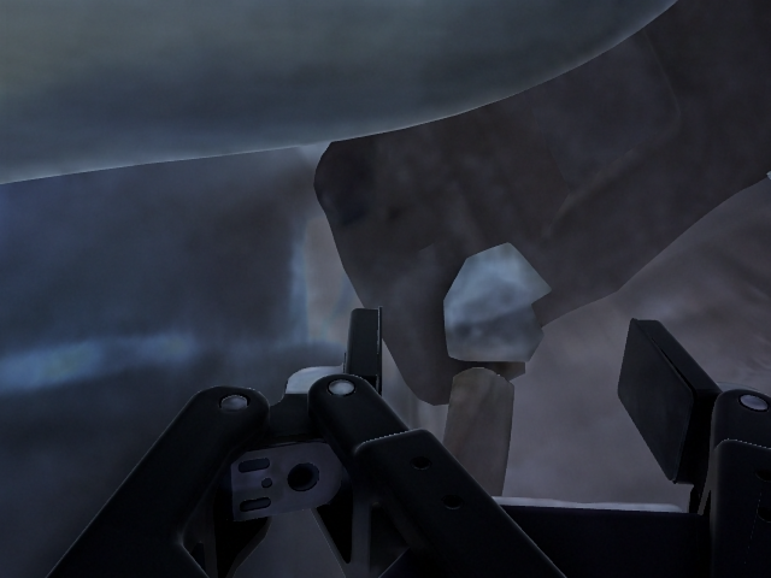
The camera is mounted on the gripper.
How far do I need to slide sideways to line up with the point at column 736, row 289 in mm?
=> right: 147 mm
If the gripper moves 70 mm in the direction it points, is it still short of the point at column 736, row 289, or not?
=> yes
Are you pointing at the point at column 541, row 319 closely enough that the miss is under 30 mm?
=> no
You're looking through the wrist camera. How would you move to aim straight at the point at column 728, row 141 in mm?
=> right: 167 mm; up: 10 mm
What's the along-axis gap between the gripper tips and the point at column 541, row 319 in mm?
=> 160 mm
Tell me the distance from the viewpoint to the point at column 728, row 141. Answer in mm.
=> 389 mm
